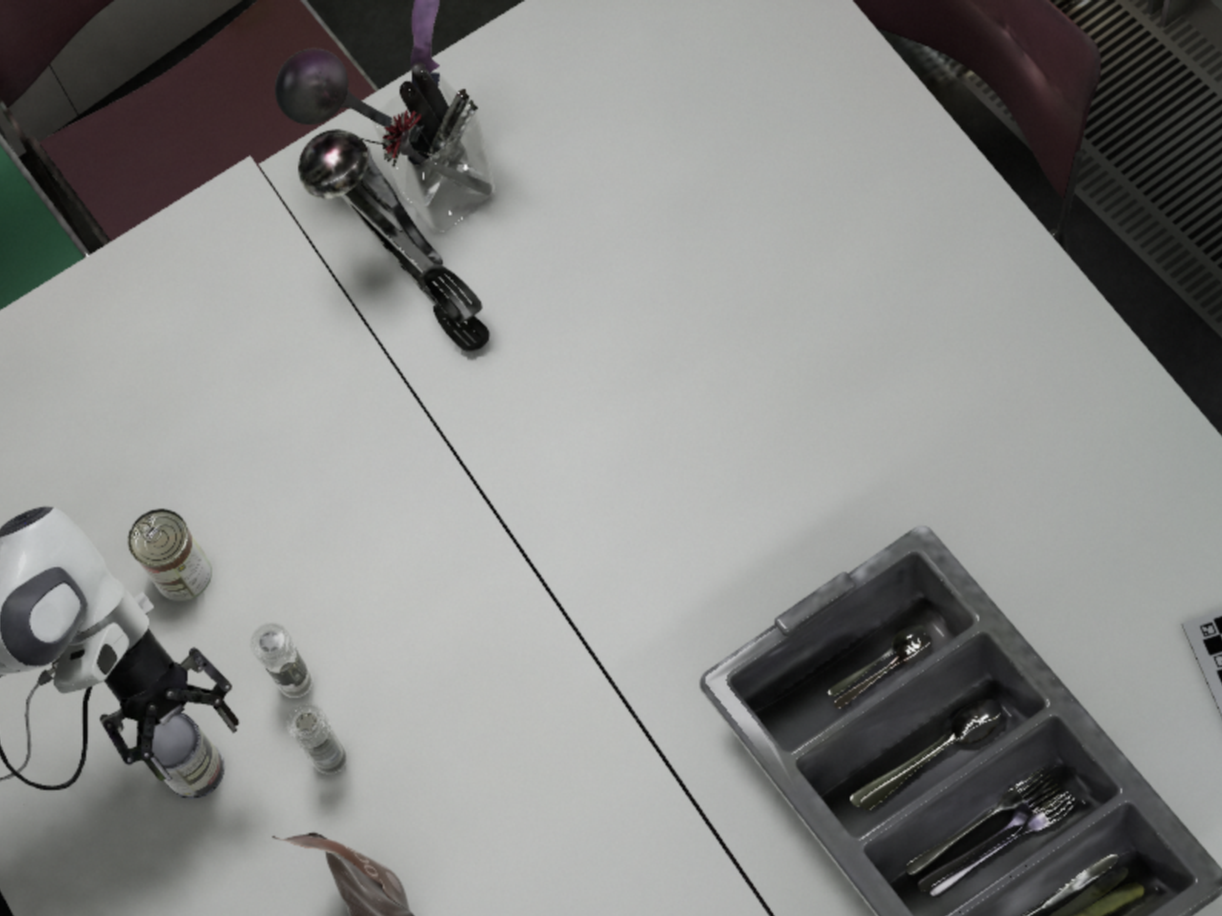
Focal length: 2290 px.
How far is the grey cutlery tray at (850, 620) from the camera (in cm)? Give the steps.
Real size: about 31.9 cm
Edges: (844, 875), (1074, 697)
Size in the image = sqrt((1074 - 844)^2 + (875 - 697)^2) = 291 px
Depth = focal length * real size / size in the image = 2290 * 31.9 / 291 = 251.0 cm
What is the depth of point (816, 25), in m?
2.94
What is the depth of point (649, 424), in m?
2.80
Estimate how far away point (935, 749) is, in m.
2.60
